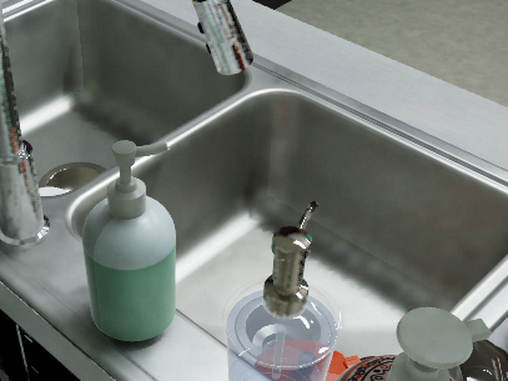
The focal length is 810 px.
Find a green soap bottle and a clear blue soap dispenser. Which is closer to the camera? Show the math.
Green soap bottle: pixel (142, 244), depth ≈ 64.4 cm
Clear blue soap dispenser: pixel (260, 326), depth ≈ 56.2 cm
Depths: 56.2 < 64.4
Answer: clear blue soap dispenser
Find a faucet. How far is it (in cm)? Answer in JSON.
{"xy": [18, 181], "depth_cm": 76.4}
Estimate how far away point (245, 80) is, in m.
1.031
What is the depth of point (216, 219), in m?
1.065
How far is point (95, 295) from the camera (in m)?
0.692
